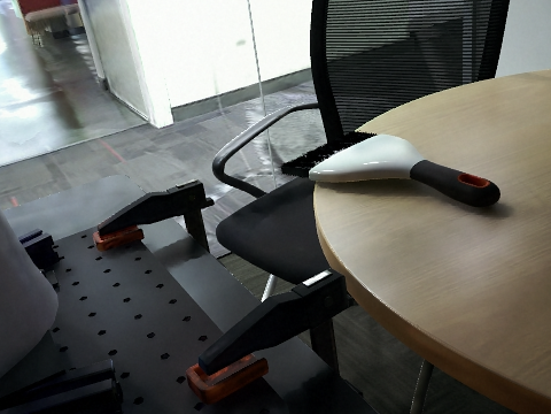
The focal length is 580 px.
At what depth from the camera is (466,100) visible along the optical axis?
3.249 ft

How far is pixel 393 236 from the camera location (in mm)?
618

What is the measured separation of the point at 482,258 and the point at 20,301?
0.418 meters

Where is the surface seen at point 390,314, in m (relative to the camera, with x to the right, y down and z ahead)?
(0.101, 0.094, 0.509)

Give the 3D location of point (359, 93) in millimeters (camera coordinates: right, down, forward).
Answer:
(197, -264, 1352)

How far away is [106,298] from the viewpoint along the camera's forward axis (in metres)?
0.410

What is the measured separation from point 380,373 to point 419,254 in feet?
3.153

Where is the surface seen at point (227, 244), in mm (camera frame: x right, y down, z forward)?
(-103, 81, 1240)

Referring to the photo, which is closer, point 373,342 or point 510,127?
point 510,127

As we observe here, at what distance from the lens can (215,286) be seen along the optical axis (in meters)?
0.427

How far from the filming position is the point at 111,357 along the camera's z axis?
0.350 meters

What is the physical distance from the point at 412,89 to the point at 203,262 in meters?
0.932

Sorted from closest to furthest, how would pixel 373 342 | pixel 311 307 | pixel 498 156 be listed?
pixel 311 307
pixel 498 156
pixel 373 342

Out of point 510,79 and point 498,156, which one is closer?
point 498,156

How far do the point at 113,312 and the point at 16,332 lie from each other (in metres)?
0.085

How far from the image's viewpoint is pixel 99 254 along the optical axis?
47.1 centimetres

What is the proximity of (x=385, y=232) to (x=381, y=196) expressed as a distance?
0.092 m

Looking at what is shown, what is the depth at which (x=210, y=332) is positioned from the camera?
358 mm

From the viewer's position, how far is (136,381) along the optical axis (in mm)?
327

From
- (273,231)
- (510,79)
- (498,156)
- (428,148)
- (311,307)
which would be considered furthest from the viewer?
(273,231)

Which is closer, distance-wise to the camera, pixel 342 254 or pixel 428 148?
pixel 342 254

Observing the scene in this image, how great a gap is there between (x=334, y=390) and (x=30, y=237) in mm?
285

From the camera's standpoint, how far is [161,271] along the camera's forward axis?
0.433 meters
